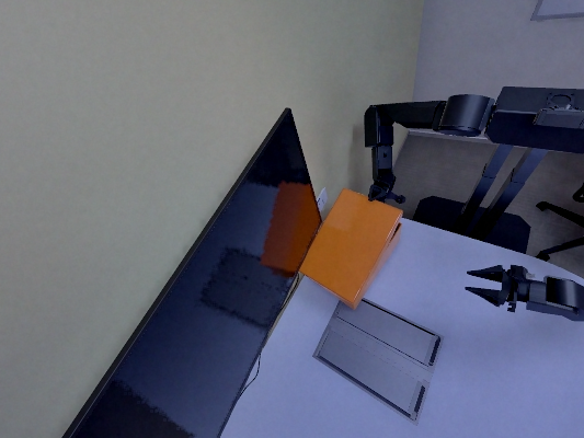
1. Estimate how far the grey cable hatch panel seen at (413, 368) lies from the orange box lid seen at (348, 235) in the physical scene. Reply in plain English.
The vector from the orange box lid seen at (348, 235) to the grey cable hatch panel seen at (413, 368) has a length of 52.6 cm.
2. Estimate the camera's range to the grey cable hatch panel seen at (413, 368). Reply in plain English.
The grey cable hatch panel seen at (413, 368) is at a depth of 91.3 cm.
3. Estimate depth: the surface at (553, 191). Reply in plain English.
Looking through the camera, the surface at (553, 191) is about 181.9 cm away.
